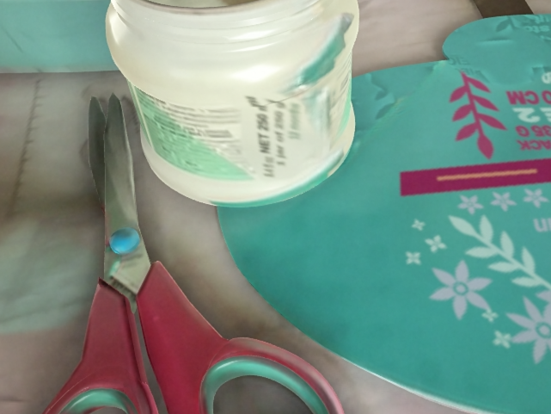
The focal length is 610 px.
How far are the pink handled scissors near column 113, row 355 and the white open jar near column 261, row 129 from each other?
0.086 m
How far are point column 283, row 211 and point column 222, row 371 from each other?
0.070 m
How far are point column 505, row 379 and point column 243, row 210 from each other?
0.110 m
